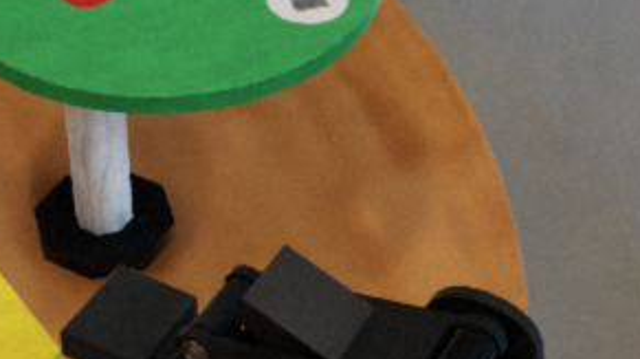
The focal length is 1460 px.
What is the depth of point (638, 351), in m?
1.00
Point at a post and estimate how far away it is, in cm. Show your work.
Pixel: (124, 212)
Edge pixels: (87, 277), (127, 144)
Size in pixels = √((127 - 87)² + (277 - 144)²) = 139 px
Real size ≈ 4.1 cm
Depth = focal length × real size / size in pixels = 1460 × 4.1 / 139 = 43.1 cm
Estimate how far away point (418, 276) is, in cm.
42.6
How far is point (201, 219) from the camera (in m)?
0.44
